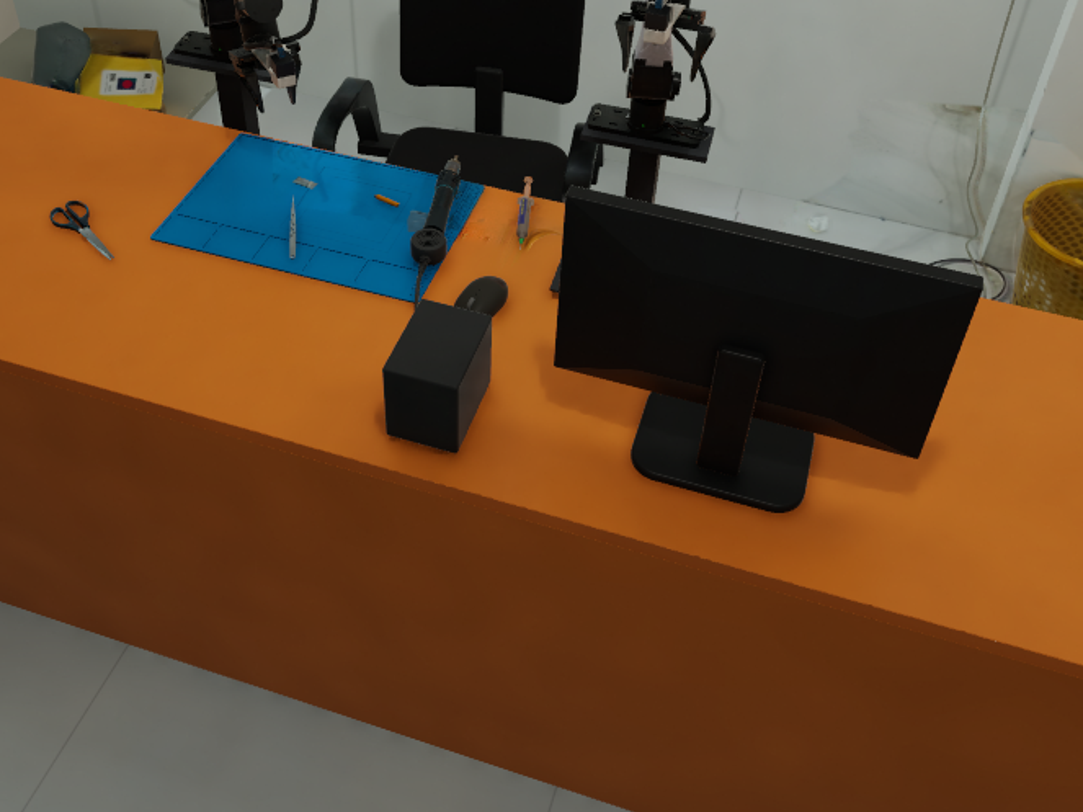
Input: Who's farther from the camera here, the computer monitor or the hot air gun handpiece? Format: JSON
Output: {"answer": "hot air gun handpiece"}
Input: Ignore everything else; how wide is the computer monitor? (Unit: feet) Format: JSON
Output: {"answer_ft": 1.5}
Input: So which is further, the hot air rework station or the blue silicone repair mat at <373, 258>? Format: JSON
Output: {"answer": "blue silicone repair mat"}
